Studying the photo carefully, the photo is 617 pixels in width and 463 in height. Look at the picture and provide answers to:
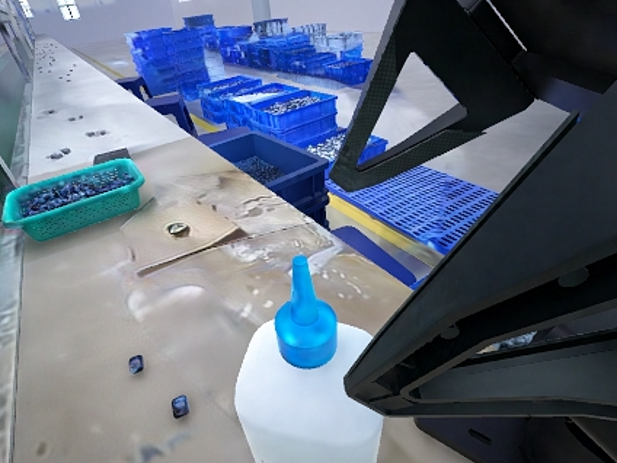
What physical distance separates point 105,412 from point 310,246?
29.6cm

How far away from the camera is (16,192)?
0.537 meters

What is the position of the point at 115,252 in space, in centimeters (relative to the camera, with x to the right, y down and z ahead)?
(-29.6, 3.3, 47.1)

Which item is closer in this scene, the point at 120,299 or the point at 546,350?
the point at 546,350

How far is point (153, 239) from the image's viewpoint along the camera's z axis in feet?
1.600

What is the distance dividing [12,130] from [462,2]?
5.013 ft

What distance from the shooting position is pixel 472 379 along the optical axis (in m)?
0.065

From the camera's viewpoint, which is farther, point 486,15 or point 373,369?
point 486,15

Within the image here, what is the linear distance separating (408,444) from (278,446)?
156 mm

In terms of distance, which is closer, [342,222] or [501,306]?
[501,306]

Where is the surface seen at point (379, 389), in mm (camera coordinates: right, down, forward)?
(14, 32, 68)

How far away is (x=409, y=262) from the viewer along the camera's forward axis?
150.9 cm

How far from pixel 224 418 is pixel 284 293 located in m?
0.151

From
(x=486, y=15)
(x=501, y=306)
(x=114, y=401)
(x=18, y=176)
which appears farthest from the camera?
(x=18, y=176)

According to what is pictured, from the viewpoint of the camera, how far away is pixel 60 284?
418 millimetres

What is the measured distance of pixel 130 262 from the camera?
1.476 ft

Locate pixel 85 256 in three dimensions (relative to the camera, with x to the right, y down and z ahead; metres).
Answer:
(-0.342, 0.040, 0.466)

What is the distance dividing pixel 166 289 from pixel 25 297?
0.194 m

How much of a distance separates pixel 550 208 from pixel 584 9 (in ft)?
0.187

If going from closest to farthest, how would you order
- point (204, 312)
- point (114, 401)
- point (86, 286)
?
1. point (114, 401)
2. point (204, 312)
3. point (86, 286)

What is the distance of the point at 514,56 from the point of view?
12.7 centimetres

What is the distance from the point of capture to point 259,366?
149mm

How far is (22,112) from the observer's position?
1284mm
